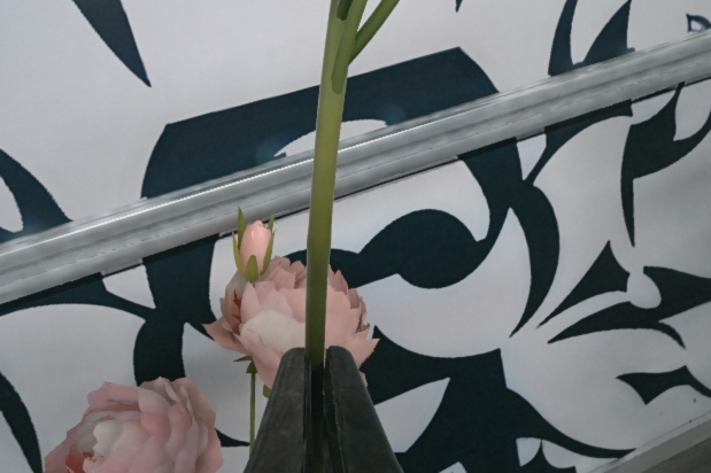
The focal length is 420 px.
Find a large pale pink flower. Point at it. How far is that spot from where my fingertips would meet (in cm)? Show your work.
Where the fingertips would meet: pixel (316, 368), depth ≈ 9.8 cm
Large pale pink flower: pixel (130, 436), depth ≈ 17.0 cm
Ahead = object depth - fingertip depth = 17.0 - 9.8 = 7.2 cm
Right of the fingertips ≈ -7.4 cm
Down from the fingertips ≈ 6.0 cm
Distance = √(ahead² + right² + down²) = √(7.2² + (-7.4)² + 6.0²) = 11.9 cm
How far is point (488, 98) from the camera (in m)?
0.33
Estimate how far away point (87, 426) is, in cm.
18.2
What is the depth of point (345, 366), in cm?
8.7
